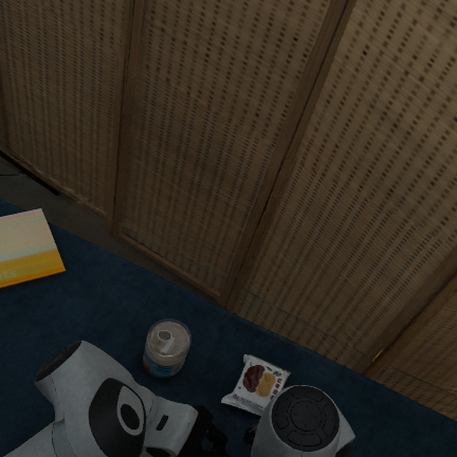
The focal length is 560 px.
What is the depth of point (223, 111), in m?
1.42
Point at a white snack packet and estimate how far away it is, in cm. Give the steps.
Position in the image: (253, 390)
Endpoints: (244, 409), (268, 362)
Apparent size = sqrt((268 - 244)^2 + (409 - 362)^2) = 53 px
Physical size ≈ 9.4 cm
Distance = focal length * physical size / apparent size = 560 * 9.4 / 53 = 99.3 cm
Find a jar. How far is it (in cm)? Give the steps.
Position in the image: (176, 369)
Endpoints: (142, 362), (179, 370)
Apparent size = sqrt((179 - 142)^2 + (370 - 362)^2) = 38 px
Physical size ≈ 6.2 cm
Distance = focal length * physical size / apparent size = 560 * 6.2 / 38 = 91.4 cm
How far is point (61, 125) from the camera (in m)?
1.81
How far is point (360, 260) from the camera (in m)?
1.40
